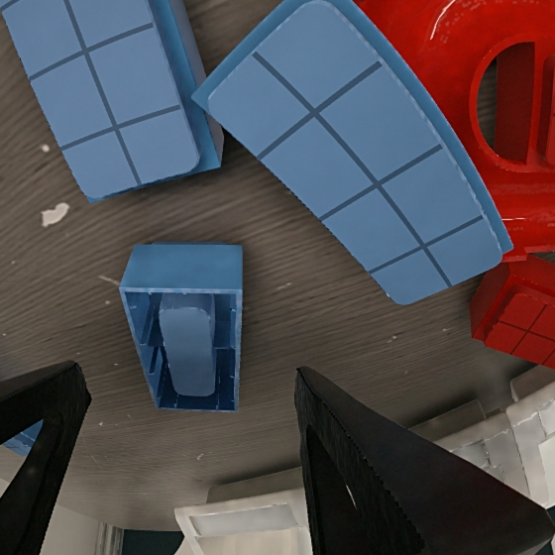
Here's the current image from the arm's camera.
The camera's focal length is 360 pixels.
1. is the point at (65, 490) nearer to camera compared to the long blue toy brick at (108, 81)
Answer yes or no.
no
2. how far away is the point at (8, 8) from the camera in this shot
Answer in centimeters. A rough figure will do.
4 centimeters
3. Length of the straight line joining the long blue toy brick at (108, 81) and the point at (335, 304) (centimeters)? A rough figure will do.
10 centimeters
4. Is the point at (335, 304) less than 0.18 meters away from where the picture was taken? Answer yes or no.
yes
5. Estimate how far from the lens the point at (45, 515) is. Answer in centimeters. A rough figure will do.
6 centimeters
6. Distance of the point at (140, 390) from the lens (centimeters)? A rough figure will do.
16 centimeters
